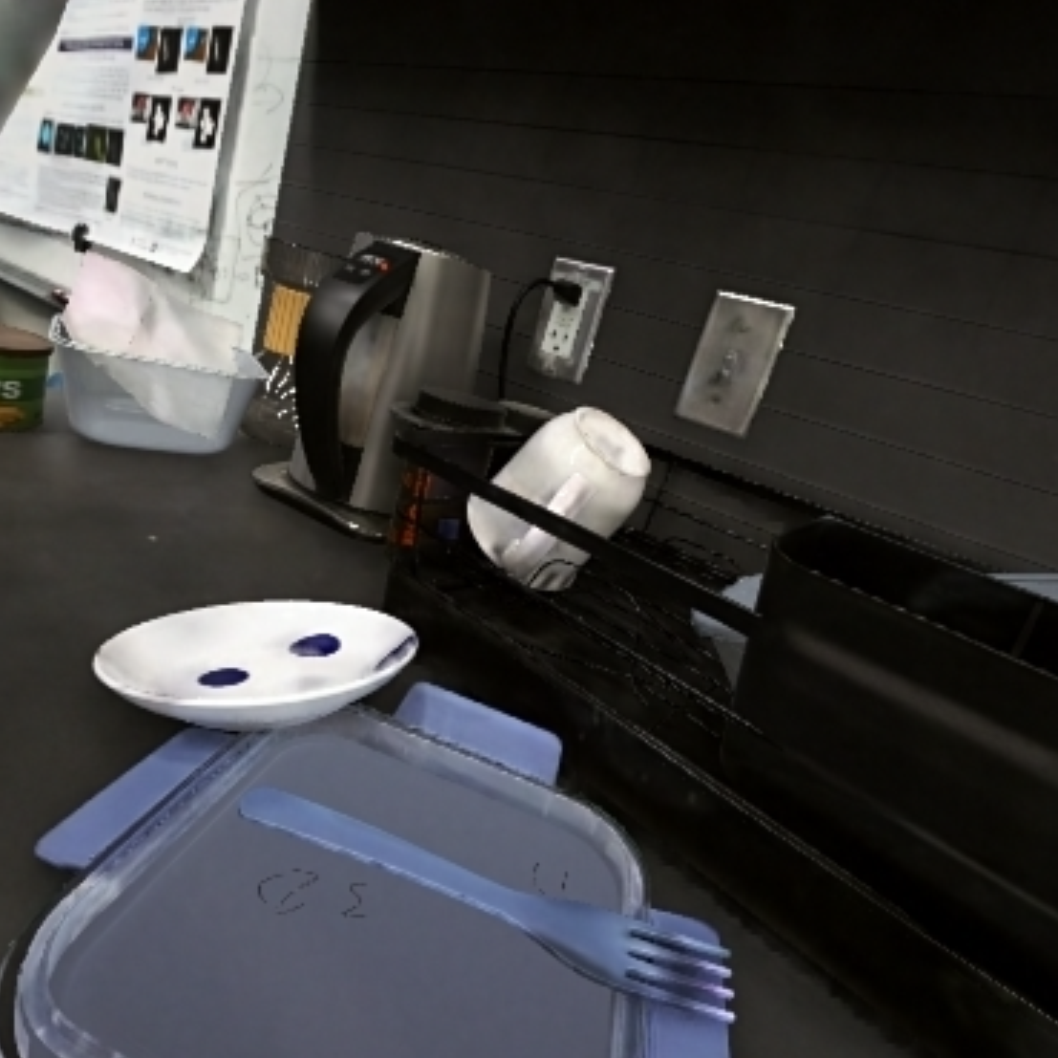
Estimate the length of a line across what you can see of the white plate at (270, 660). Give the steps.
Real span: about 12.7 cm
Opposite edges: (95, 666), (404, 666)
Span in pixels = 404 - 95 = 309 px
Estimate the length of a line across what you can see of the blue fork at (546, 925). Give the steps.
Real span: about 17.6 cm
Opposite edges: (241, 816), (733, 992)
Span in pixels = sqrt((733 - 241)^2 + (992 - 816)^2) = 523 px
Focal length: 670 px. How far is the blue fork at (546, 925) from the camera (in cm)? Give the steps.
Distance = focal length * real span / span in pixels = 670 * 17.6 / 523 = 22.5 cm
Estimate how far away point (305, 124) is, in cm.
83.3
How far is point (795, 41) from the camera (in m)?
0.52
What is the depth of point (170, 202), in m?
1.22
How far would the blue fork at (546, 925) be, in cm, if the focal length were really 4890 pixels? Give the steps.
Distance = focal length * real span / span in pixels = 4890 * 17.6 / 523 = 164.6 cm
